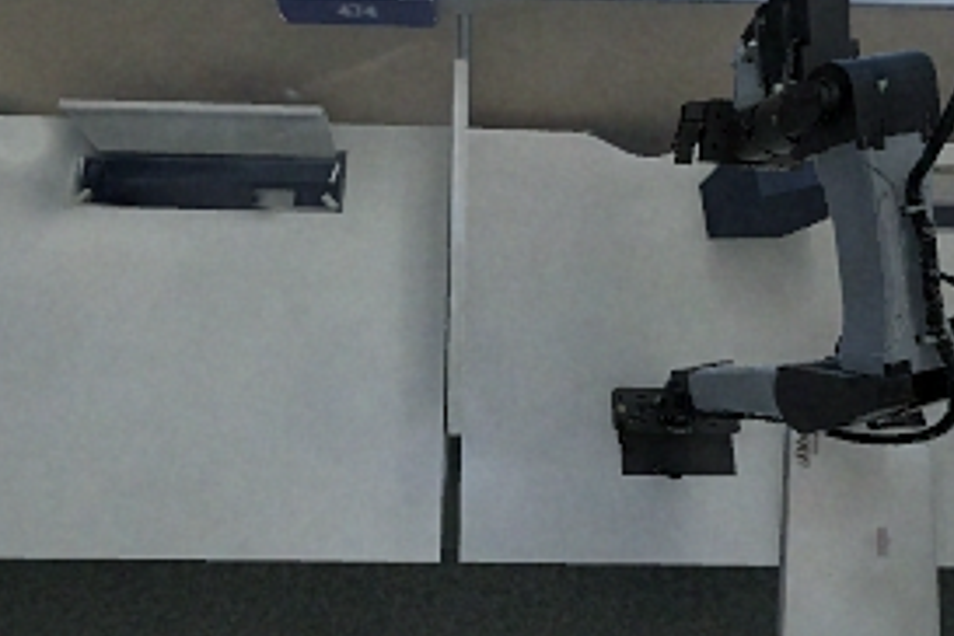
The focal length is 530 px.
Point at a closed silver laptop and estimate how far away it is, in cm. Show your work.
Location: (850, 546)
Edges: (779, 545), (936, 551)
Apparent size = sqrt((936 - 779)**2 + (551 - 545)**2) = 157 px
Physical size ~ 23.8 cm
Distance from the camera = focal length * physical size / apparent size = 530 * 23.8 / 157 = 80.3 cm
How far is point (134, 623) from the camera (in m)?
1.435
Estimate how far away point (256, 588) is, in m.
1.464
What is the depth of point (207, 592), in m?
1.458
